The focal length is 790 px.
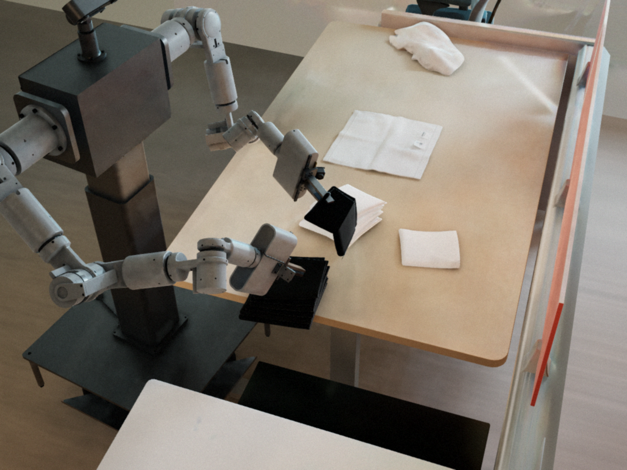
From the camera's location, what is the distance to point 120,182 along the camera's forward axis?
2.04 metres

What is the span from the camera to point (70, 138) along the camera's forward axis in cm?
179.1

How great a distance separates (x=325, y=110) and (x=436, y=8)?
0.84m

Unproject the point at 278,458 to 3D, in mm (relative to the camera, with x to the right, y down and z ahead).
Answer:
(-72, 461, 1627)

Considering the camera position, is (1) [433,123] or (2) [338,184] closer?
(2) [338,184]

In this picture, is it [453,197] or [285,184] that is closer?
[285,184]

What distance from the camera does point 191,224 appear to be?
7.228ft

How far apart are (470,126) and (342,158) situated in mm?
456

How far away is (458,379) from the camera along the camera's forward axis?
8.908 feet

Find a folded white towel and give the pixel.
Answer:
(428,246)

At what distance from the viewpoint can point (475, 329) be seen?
1.91 metres

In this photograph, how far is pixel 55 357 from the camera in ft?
7.99

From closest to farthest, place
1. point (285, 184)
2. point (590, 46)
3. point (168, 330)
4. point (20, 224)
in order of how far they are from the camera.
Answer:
point (20, 224)
point (285, 184)
point (168, 330)
point (590, 46)

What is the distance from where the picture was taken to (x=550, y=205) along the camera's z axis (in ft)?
7.25

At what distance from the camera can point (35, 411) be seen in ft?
8.63

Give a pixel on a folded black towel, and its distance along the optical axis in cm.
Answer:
(335, 216), 188.8 cm

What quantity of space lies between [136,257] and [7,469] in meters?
1.24

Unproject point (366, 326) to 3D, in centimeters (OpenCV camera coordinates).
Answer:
(12.9, 22.3, 191.7)

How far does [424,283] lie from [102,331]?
1.09 m
